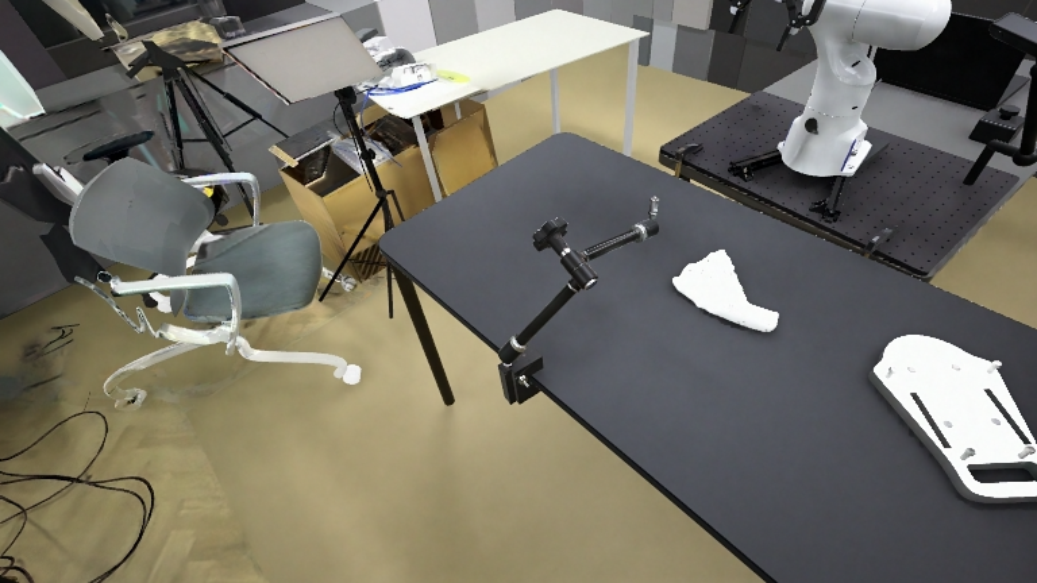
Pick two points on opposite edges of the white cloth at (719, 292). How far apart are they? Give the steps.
True size ≈ 17.0 cm
Opposite edges: (695, 263), (749, 327)
Size in the image = √((749 − 695)² + (327 − 263)²) = 84 px
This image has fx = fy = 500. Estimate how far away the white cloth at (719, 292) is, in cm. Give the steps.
Distance from the camera = focal length × true size ÷ size in the image = 500 × 17.0 ÷ 84 = 101.2 cm
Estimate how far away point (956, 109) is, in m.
1.413
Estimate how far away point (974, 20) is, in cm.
127.8
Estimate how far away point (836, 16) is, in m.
0.982
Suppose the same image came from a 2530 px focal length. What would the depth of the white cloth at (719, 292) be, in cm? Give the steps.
Distance from the camera = focal length × true size ÷ size in the image = 2530 × 17.0 ÷ 84 = 512.0 cm
